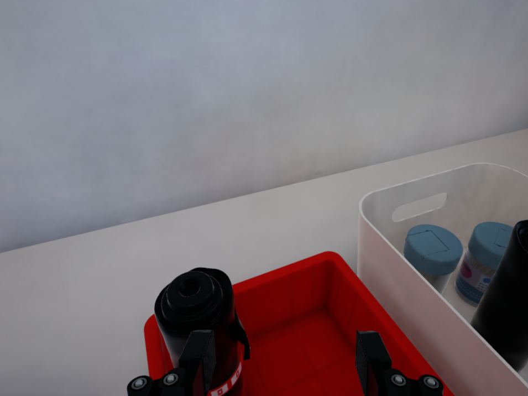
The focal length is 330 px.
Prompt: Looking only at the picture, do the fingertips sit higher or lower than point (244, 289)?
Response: Lower

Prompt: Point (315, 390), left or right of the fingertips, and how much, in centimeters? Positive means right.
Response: 2.6

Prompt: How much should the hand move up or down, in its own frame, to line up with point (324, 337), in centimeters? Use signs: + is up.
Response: -11.4

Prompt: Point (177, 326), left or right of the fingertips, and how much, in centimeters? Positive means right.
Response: -5.4

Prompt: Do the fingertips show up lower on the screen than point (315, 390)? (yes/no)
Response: No

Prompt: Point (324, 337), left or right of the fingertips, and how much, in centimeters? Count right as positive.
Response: 3.8

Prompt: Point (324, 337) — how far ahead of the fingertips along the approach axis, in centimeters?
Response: 15.2

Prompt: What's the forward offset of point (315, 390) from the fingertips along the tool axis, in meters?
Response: 0.109

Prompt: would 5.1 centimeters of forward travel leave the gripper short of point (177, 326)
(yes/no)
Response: No

